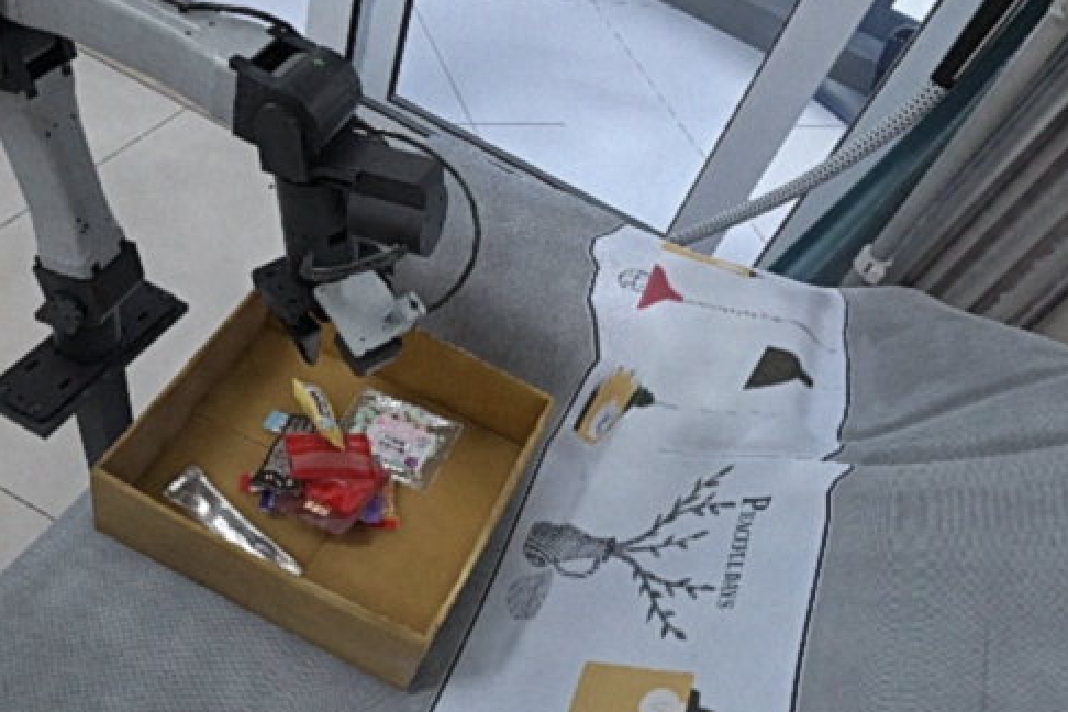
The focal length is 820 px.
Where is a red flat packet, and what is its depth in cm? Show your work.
Pixel: (319, 458)
Edge pixels: (287, 455), (370, 455)
Apparent size = 370 - 287 = 83 px
Physical size: about 8.0 cm
Depth = focal length * physical size / apparent size = 820 * 8.0 / 83 = 79.0 cm
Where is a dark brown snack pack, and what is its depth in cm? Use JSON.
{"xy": [280, 480], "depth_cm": 75.7}
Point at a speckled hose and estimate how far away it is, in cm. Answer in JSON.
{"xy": [783, 194], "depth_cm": 112.2}
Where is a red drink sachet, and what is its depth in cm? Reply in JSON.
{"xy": [321, 508], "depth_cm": 74.7}
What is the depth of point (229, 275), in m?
1.425
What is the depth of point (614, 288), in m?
0.878
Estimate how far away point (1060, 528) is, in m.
0.581
